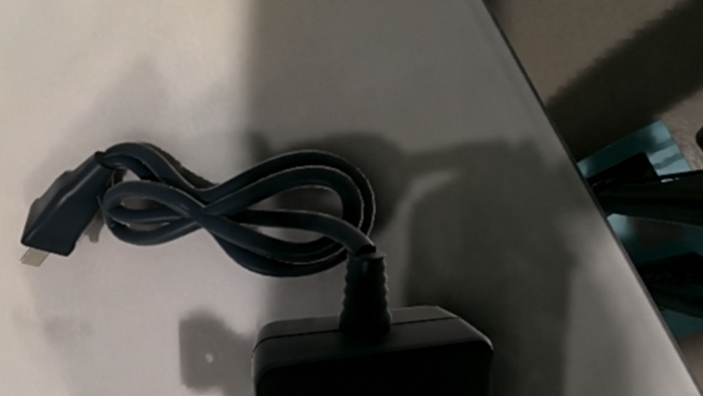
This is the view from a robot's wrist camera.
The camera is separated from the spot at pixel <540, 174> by 96mm.
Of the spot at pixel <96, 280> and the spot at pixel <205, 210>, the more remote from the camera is the spot at pixel <96, 280>.
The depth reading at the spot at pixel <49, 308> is 196mm.
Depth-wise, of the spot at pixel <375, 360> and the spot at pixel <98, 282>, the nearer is the spot at pixel <375, 360>.
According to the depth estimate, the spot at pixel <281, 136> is 129mm from the camera.
